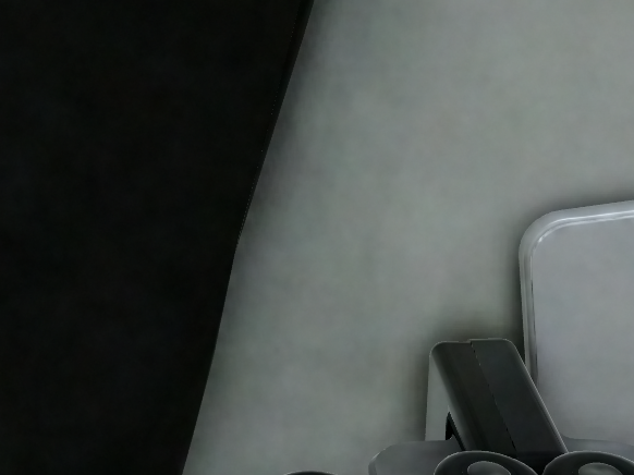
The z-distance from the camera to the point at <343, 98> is 6.2 inches.
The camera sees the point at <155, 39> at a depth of 4.5 inches.
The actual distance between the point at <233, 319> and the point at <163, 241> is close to 1.8 inches.
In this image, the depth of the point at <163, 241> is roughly 4.9 inches.
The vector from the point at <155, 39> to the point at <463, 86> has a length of 2.2 inches.
